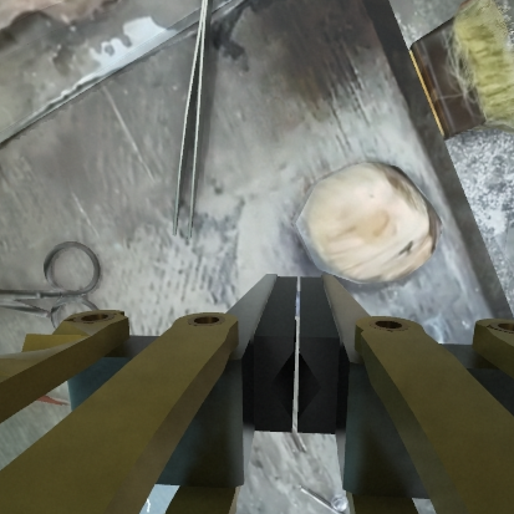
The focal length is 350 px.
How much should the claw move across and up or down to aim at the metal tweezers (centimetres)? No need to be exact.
5 left, 11 up
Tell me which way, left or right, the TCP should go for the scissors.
left
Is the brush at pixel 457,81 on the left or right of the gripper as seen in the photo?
right
